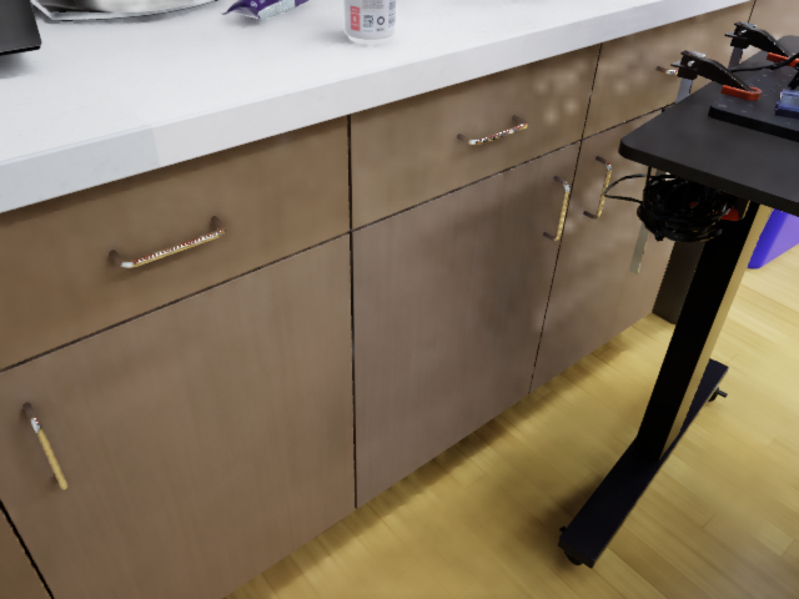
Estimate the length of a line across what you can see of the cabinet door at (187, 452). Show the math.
Physical size ≈ 42.9 cm
Edges: (13, 522), (352, 388)
Size in pixels = √((352 - 13)² + (522 - 388)²) = 365 px
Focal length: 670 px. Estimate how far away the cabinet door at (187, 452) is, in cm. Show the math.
Distance = focal length · physical size / size in pixels = 670 · 42.9 / 365 = 78.7 cm
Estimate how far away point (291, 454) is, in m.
0.939
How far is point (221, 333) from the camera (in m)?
0.744
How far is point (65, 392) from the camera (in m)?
0.651
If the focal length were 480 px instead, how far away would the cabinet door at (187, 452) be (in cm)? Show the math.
Distance = focal length · physical size / size in pixels = 480 · 42.9 / 365 = 56.4 cm
